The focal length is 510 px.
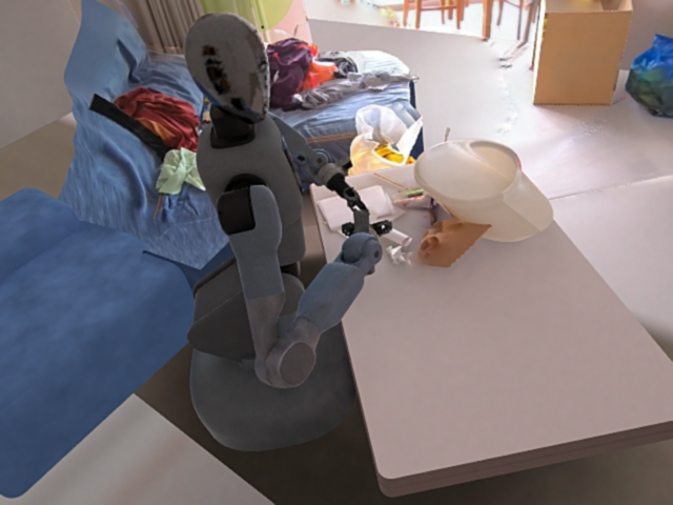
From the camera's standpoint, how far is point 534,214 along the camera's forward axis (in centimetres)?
160.5

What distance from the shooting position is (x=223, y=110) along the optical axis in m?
1.132

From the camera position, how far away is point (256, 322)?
1.087 metres

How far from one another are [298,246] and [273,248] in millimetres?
273

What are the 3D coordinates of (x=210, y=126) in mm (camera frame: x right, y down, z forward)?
(-311, -311, 1253)

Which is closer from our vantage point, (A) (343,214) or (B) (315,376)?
(B) (315,376)

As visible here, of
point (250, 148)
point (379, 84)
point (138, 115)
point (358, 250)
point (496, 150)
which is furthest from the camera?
point (379, 84)

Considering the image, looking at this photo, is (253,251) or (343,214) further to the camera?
(343,214)

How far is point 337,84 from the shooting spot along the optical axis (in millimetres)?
2731

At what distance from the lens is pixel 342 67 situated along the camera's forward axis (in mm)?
2786

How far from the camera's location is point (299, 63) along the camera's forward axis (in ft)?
8.997

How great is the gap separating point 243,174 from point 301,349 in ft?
1.342

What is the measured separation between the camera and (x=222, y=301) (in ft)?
4.874

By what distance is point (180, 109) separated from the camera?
2544 mm

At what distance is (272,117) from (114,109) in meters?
1.146

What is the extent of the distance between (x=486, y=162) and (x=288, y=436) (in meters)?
1.163

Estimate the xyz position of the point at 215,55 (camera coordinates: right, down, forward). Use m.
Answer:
(-0.247, -0.401, 1.030)
